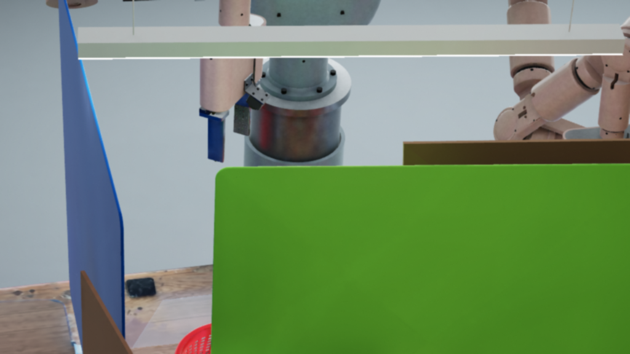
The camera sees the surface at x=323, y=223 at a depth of nine feet.
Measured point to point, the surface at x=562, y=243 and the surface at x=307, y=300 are one foot apart.
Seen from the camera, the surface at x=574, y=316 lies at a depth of nine feet.
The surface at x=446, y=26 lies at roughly nine feet from the camera.
